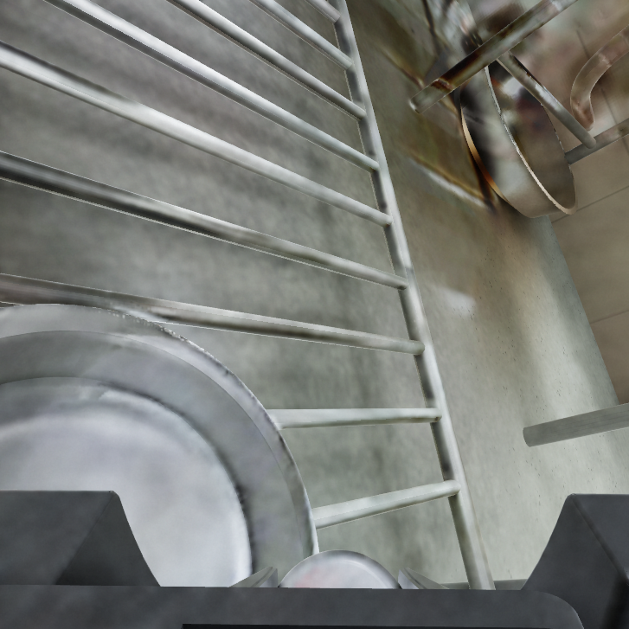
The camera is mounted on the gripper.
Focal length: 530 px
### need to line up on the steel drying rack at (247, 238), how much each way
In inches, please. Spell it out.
three inches to the left, one inch up

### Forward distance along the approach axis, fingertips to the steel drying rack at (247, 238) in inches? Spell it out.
thirteen inches

